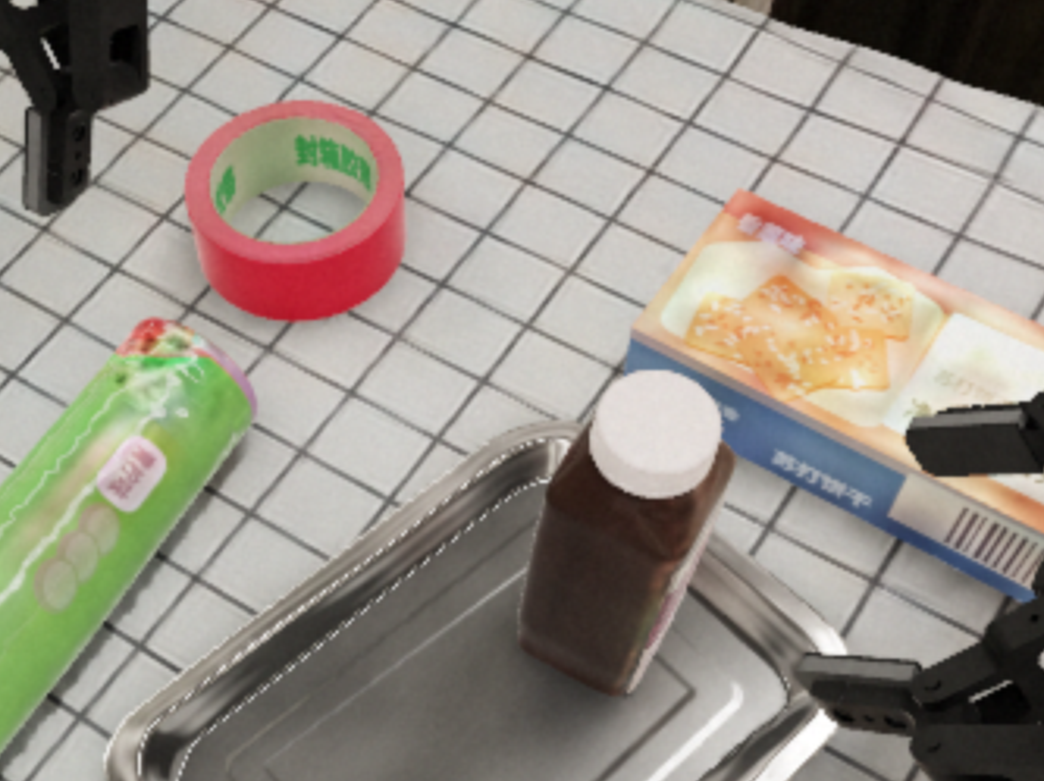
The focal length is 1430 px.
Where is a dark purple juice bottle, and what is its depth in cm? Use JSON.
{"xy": [597, 619], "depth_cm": 51.6}
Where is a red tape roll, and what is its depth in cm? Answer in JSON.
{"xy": [330, 265], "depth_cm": 64.6}
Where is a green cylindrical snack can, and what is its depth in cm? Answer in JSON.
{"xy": [79, 559], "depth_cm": 55.5}
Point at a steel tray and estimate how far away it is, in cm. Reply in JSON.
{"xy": [402, 779], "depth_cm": 55.6}
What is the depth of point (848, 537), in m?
0.601
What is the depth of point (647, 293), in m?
0.673
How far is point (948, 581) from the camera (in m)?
0.587
